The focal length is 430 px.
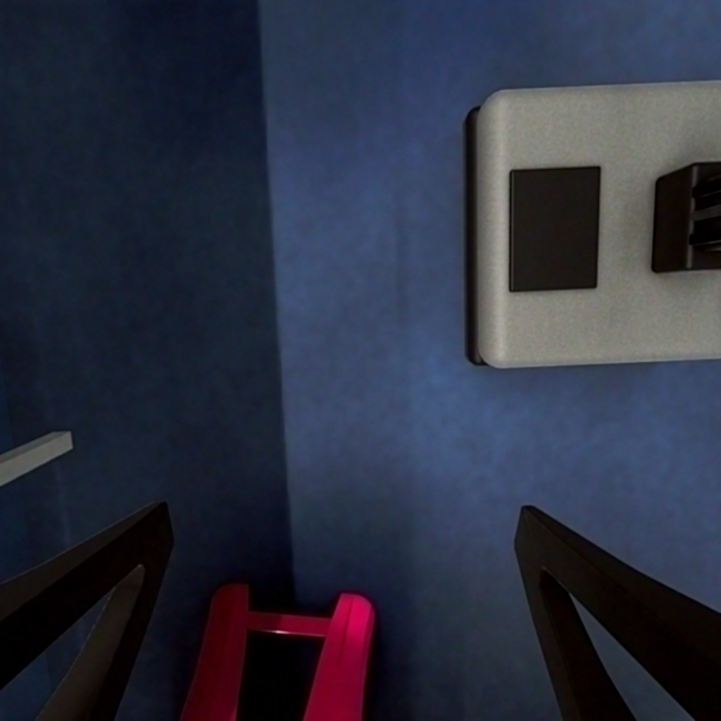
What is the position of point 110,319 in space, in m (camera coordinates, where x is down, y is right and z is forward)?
(-0.090, -0.546, 0.941)

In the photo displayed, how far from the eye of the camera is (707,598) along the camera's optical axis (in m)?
1.044

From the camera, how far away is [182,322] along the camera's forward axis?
0.943 m

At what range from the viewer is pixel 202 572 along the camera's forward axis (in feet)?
3.368

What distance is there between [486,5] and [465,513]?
3.540 ft

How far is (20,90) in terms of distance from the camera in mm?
876

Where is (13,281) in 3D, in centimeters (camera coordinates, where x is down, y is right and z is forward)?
(-16.9, -75.0, 92.9)

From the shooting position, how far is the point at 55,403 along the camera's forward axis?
96.7cm

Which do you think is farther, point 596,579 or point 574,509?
point 574,509

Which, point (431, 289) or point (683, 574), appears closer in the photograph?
point (431, 289)

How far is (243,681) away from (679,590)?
1091mm

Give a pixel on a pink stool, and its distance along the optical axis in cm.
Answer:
(343, 688), 82.0 cm

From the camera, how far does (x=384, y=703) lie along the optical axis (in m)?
1.079

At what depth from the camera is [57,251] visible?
3.020 ft

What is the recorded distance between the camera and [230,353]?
954 mm

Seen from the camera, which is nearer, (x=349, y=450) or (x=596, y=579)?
(x=596, y=579)

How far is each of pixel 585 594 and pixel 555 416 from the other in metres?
0.987

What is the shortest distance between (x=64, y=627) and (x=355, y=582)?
1.079 meters
